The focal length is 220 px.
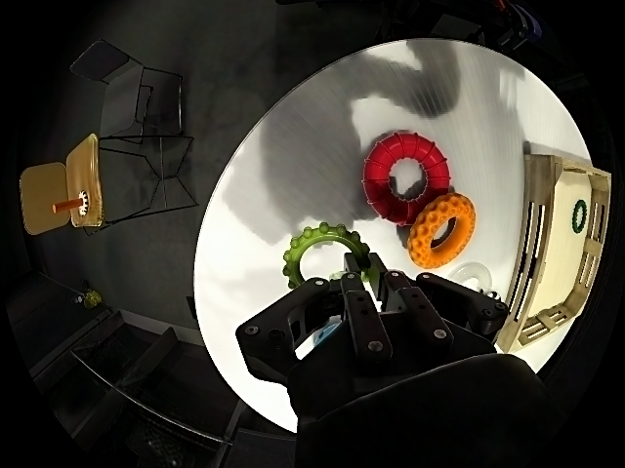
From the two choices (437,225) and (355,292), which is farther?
(437,225)

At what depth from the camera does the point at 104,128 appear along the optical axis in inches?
32.79

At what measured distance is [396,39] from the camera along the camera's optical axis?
0.703 feet

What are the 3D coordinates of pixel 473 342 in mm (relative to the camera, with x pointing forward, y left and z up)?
(62, -64, -43)

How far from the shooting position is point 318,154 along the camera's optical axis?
0.693 ft

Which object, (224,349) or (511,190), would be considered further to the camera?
(224,349)

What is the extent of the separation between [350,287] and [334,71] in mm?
213

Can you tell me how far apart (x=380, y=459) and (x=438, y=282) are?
10.5cm

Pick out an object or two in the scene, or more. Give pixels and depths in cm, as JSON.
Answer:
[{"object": "stacking post", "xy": [75, 204], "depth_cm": 55.8}, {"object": "dark grey chair", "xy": [115, 92], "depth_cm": 76.3}, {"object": "red ring", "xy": [382, 156], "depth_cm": 18.2}, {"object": "wooden tray", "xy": [538, 271], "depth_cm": 16.8}, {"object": "knobbed green ring", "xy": [310, 235], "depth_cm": 14.9}, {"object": "yellow chair", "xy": [86, 159], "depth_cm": 57.1}]

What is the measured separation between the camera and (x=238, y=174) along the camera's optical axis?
0.22 metres

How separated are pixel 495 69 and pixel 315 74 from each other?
0.24m

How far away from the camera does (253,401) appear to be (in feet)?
1.12

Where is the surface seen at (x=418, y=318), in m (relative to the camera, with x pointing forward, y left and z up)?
(0.074, -0.042, -0.033)

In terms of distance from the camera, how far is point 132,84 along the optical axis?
748 millimetres

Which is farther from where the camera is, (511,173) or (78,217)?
(78,217)

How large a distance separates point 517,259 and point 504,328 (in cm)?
11.4

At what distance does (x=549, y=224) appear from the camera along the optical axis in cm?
15.0

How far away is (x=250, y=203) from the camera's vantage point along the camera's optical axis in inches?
9.10
